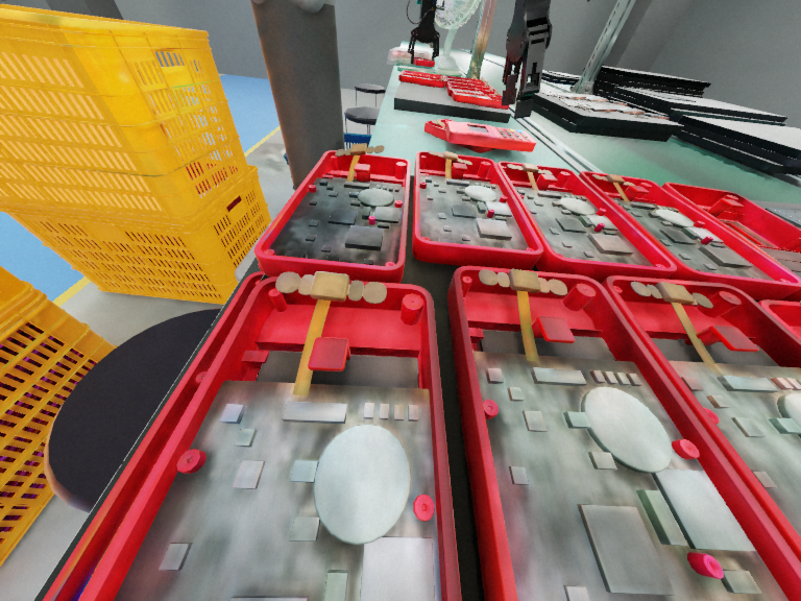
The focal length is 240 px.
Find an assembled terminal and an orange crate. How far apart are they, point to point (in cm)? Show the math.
Assembled terminal: pixel (461, 131), depth ≈ 33.6 cm
Orange crate: pixel (94, 52), depth ≈ 48.8 cm
Offset in the image plane ≈ 75.2 cm
Depth offset = 48.8 - 33.6 = 15.2 cm
Distance = sqrt(offset in the image plane^2 + depth offset^2) = sqrt(75.2^2 + 15.2^2) = 76.7 cm
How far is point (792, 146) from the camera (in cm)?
43.2
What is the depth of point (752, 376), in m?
0.08
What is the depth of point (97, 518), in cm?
6.1
